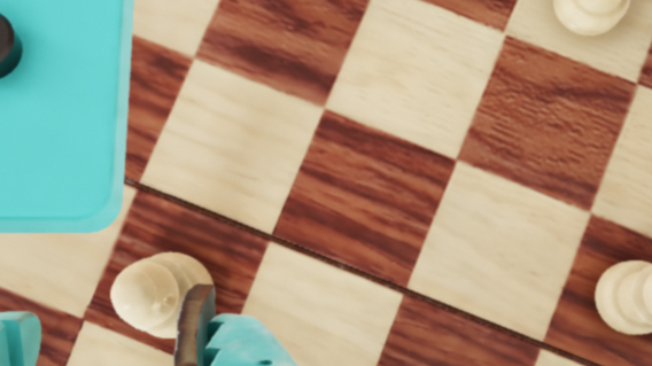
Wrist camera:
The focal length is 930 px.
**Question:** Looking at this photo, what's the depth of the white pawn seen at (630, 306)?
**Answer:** Estimated at 18.5 centimeters.

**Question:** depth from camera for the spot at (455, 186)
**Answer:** That's 19.9 centimeters.

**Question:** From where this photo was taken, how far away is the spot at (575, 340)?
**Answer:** Looks like 19.5 centimeters.

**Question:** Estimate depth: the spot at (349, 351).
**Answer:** The spot at (349, 351) sits about 19.4 centimeters away.

